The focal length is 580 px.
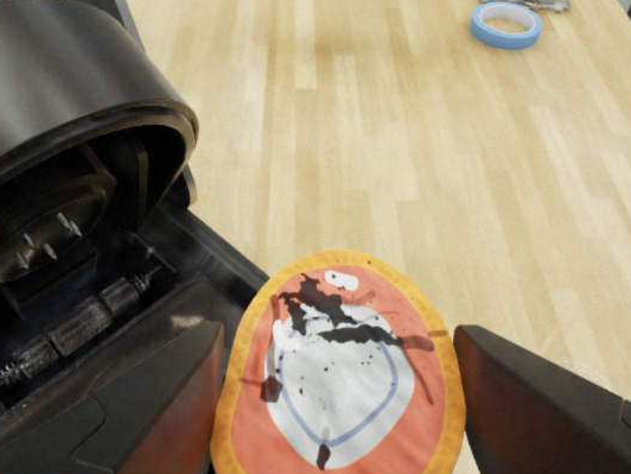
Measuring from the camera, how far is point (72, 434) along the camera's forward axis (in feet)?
0.208

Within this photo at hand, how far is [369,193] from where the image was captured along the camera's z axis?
0.630m

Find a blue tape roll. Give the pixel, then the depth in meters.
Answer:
(491,7), 0.860 meters

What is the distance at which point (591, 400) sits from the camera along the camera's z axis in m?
0.076

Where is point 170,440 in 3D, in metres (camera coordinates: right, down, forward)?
(-0.018, 0.025, 0.074)

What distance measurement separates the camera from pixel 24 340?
9.00 inches

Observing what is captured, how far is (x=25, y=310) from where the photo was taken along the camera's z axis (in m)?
0.192

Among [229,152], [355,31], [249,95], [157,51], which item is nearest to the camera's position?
[229,152]

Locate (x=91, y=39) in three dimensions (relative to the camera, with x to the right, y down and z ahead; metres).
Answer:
(-0.053, -0.047, 0.137)

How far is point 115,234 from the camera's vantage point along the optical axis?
9.78 inches

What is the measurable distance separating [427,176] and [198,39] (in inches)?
15.36

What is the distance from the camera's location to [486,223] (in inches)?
23.94

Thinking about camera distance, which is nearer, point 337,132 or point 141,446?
point 141,446

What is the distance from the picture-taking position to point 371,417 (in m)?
0.099

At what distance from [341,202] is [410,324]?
510 mm

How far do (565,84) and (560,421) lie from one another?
79.2cm

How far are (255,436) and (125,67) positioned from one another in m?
0.093

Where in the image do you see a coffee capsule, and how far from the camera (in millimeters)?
(318, 416), 100 millimeters

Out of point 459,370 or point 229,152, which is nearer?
point 459,370
